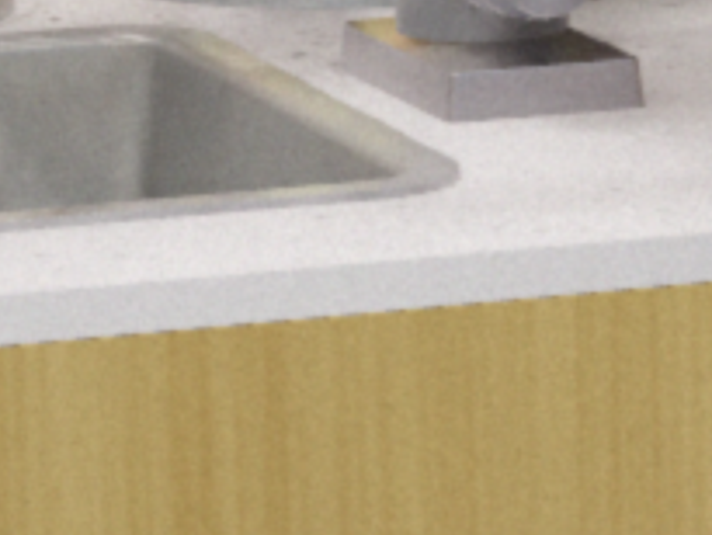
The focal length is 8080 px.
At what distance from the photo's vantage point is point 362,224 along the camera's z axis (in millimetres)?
1827

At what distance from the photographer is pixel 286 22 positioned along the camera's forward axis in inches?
83.22

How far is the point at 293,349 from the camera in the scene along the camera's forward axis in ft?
5.840

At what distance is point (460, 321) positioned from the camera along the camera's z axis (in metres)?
1.791

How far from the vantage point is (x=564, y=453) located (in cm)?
180.3

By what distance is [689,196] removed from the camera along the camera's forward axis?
1.849 meters

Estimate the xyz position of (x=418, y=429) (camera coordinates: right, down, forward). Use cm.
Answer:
(1.4, 3.6, 179.2)

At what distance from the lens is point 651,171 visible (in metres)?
1.881

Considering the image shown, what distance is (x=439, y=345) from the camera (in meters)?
1.790

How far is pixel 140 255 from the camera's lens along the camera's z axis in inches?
70.79
